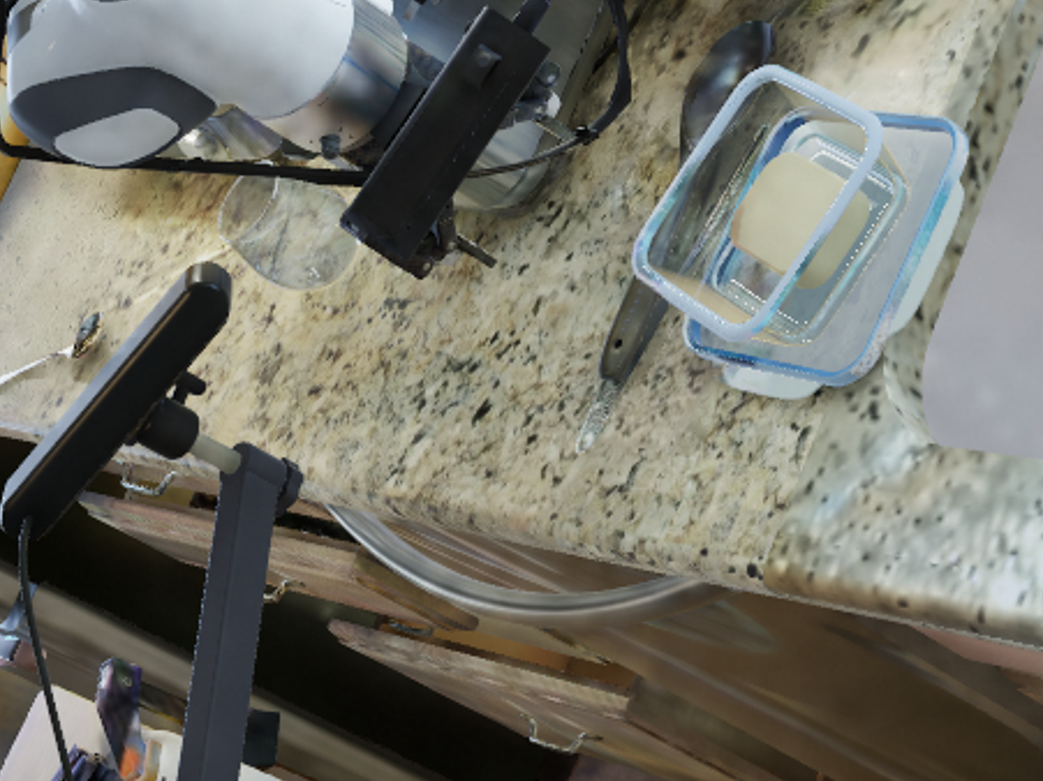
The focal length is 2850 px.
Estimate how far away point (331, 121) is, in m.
1.497
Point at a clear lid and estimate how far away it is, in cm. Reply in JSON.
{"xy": [891, 278], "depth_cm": 164.5}
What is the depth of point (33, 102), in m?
1.473
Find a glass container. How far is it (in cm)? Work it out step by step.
Pixel: (713, 285)
Opposite edges: (703, 324), (852, 101)
Apparent span = sqrt((852 - 703)^2 + (324 - 101)^2) = 268 px
Real span ≈ 15.6 cm
Distance from the camera = focal length * real span / apparent span = 2850 * 15.6 / 268 = 165.9 cm
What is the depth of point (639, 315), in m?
1.787
